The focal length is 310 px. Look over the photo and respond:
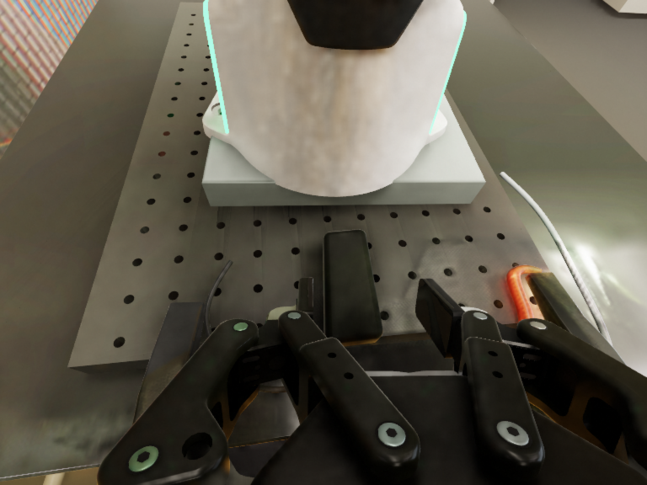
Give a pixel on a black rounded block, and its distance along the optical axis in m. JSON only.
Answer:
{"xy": [353, 313], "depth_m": 0.168}

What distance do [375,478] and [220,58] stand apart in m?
0.201

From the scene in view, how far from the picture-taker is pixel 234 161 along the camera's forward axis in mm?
211

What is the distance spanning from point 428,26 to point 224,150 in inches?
5.65

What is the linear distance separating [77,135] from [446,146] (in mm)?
322

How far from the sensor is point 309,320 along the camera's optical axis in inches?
4.31

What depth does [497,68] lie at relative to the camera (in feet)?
1.297

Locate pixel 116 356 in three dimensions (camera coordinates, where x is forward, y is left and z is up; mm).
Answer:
(163, 110, -61)

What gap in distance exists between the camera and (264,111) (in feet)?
0.580

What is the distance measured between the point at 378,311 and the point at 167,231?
0.148 metres

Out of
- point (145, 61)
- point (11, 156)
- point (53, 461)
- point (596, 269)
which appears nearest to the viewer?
point (53, 461)

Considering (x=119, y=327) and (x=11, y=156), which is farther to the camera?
(x=11, y=156)

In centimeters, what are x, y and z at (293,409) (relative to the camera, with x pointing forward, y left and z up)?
(17.3, 1.7, -9.4)

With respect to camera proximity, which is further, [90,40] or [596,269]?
[90,40]

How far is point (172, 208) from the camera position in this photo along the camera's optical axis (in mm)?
218

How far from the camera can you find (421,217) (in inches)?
9.00

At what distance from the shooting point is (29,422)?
0.530 feet

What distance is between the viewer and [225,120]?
20.7 centimetres
